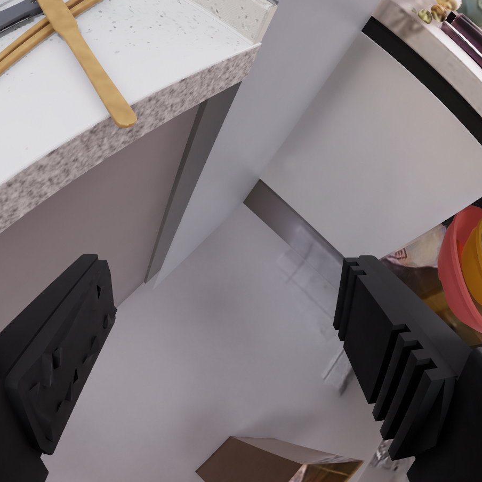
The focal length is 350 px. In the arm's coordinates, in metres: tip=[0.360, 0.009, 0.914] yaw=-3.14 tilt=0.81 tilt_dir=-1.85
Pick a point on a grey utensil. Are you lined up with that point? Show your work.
Grey utensil: pixel (15, 16)
Spot straight below the gripper: (125, 372)
Gap right in the picture ≈ -0.145 m
Gap up in the picture ≈ 0.212 m
Picture right, in the arm's axes = (cos(yaw), sin(yaw)) = (cos(-3.14), sin(-3.14)) = (-1.000, -0.002)
Picture up, in the arm's axes = (-sin(yaw), cos(yaw)) = (0.002, -1.000)
Move = gap right × picture right + gap up × picture up = -0.145 × (-1.000, -0.002) + 0.212 × (0.002, -1.000) = (0.145, -0.212) m
New position = tip + move = (0.360, 0.009) + (0.145, -0.212) = (0.505, -0.203) m
Distance to move = √(0.145² + (-0.212)²) = 0.257 m
Lined up (within 0.02 m)? 0.257 ≥ 0.02, so no
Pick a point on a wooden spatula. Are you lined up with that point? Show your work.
Wooden spatula: pixel (46, 1)
Spot straight below the gripper: (125, 372)
Gap right in the picture ≈ -0.125 m
Gap up in the picture ≈ 0.232 m
Picture right, in the arm's axes = (cos(yaw), sin(yaw)) = (cos(-3.14), sin(-3.14)) = (-1.000, -0.002)
Picture up, in the arm's axes = (-sin(yaw), cos(yaw)) = (0.002, -1.000)
Move = gap right × picture right + gap up × picture up = -0.125 × (-1.000, -0.002) + 0.232 × (0.002, -1.000) = (0.125, -0.232) m
New position = tip + move = (0.360, 0.009) + (0.125, -0.232) = (0.485, -0.223) m
Distance to move = √(0.125² + (-0.232)²) = 0.264 m
Lined up (within 0.02 m)? 0.264 ≥ 0.02, so no
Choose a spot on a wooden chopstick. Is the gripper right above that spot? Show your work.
Wooden chopstick: pixel (15, 53)
Spot straight below the gripper: (125, 372)
Gap right in the picture ≈ -0.125 m
Gap up in the picture ≈ 0.169 m
Picture right, in the arm's axes = (cos(yaw), sin(yaw)) = (cos(-3.14), sin(-3.14)) = (-1.000, -0.002)
Picture up, in the arm's axes = (-sin(yaw), cos(yaw)) = (0.002, -1.000)
Move = gap right × picture right + gap up × picture up = -0.125 × (-1.000, -0.002) + 0.169 × (0.002, -1.000) = (0.125, -0.169) m
New position = tip + move = (0.360, 0.009) + (0.125, -0.169) = (0.485, -0.160) m
Distance to move = √(0.125² + (-0.169)²) = 0.210 m
Lined up (within 0.02 m)? 0.210 ≥ 0.02, so no
